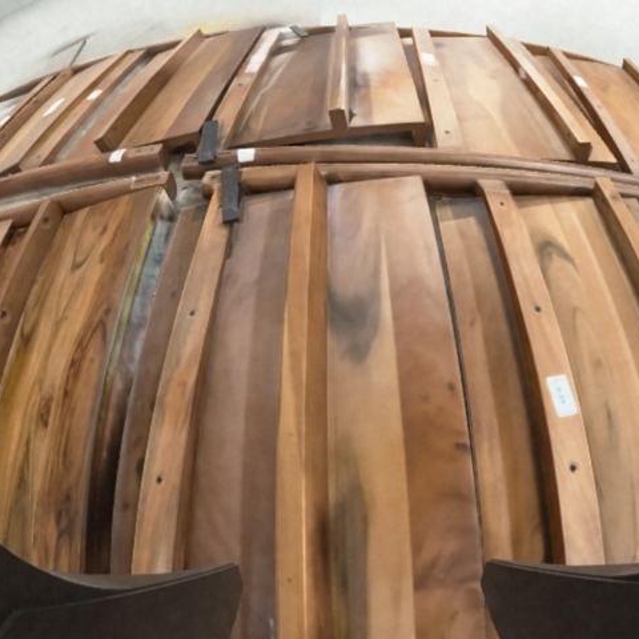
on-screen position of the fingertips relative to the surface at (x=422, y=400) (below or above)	below
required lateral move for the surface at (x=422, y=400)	right
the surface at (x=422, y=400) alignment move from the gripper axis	5.4 cm to the right / 3.7 cm down
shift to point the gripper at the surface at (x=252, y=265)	10.3 cm to the left / 5.4 cm up
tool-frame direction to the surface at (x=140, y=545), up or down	down
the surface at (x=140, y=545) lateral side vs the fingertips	left
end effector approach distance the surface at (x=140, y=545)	11.9 cm
